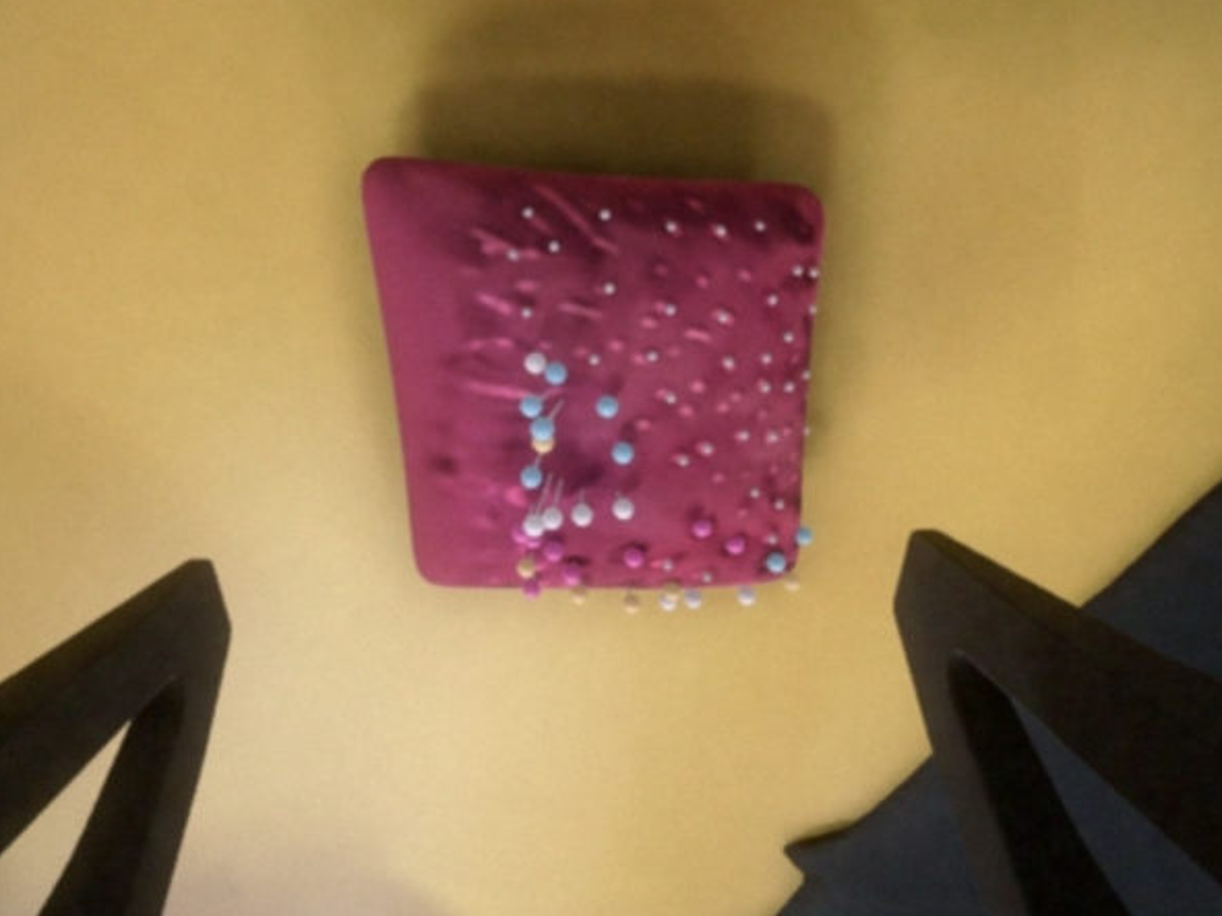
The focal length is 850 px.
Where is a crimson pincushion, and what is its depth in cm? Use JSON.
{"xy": [637, 333], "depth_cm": 14.9}
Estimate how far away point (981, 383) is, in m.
0.185
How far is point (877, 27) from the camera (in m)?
0.165
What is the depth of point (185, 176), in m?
0.182
